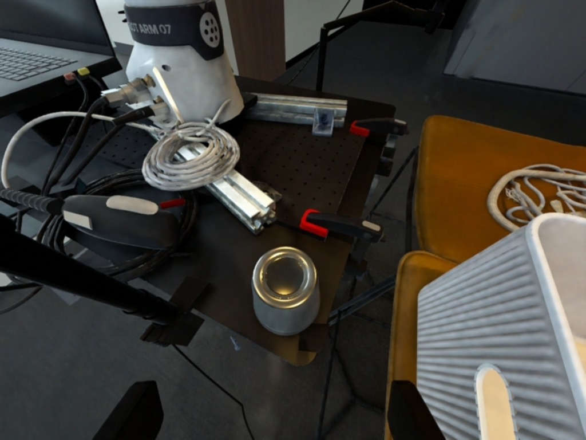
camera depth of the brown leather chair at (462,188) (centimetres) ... 41.1
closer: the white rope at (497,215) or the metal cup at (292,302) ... metal cup
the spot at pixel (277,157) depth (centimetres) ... 37.2
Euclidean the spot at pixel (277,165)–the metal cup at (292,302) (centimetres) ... 25.7
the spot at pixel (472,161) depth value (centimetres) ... 45.5
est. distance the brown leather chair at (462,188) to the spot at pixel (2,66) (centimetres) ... 91.8
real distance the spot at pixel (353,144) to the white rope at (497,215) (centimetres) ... 28.2
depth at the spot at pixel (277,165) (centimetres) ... 35.8
